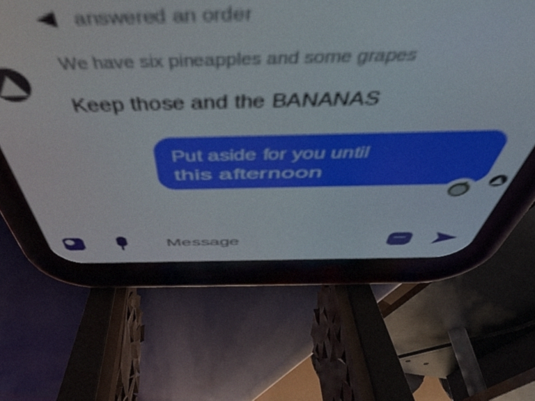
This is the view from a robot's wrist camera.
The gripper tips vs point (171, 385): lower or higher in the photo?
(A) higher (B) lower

A

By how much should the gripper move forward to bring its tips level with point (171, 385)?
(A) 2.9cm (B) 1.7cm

B

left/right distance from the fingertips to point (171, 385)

left 1.7cm

